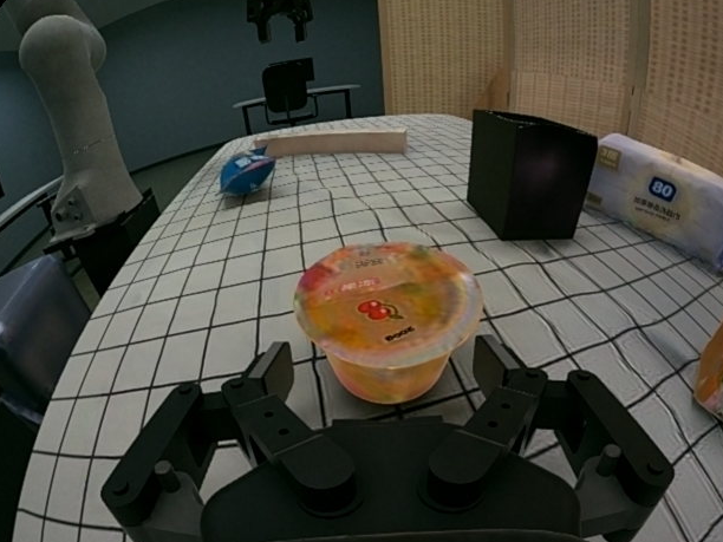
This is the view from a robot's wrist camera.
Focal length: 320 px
What is the true 3D distance from the blue snack bag at [249, 165] to the long white box at [391, 139]?
(1) 37.8 cm
(2) 26.0 cm
Answer:
2
Checking: how far is the long white box at [391, 139] from my camera right now?
(1) 54.1 cm
(2) 92.0 cm
Answer:
1
Camera-to-blue snack bag at [249, 165] range?
(1) 80.9 cm
(2) 40.3 cm
Answer:
2
